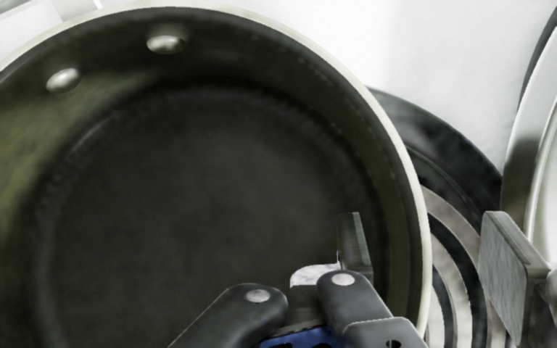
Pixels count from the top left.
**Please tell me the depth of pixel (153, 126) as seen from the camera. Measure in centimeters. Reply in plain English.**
Looking through the camera, pixel (153, 126) is about 22.1 centimeters away.

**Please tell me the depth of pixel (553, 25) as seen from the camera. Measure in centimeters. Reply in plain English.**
Looking through the camera, pixel (553, 25) is about 22.8 centimeters away.

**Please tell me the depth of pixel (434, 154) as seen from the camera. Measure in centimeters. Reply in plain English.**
Looking through the camera, pixel (434, 154) is about 23.8 centimeters away.

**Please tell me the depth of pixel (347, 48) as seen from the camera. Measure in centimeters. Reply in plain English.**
Looking through the camera, pixel (347, 48) is about 22.6 centimeters away.

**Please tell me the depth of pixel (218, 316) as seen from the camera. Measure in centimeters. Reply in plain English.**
Looking through the camera, pixel (218, 316) is about 11.4 centimeters away.

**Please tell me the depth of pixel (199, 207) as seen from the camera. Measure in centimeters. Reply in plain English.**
Looking through the camera, pixel (199, 207) is about 21.5 centimeters away.

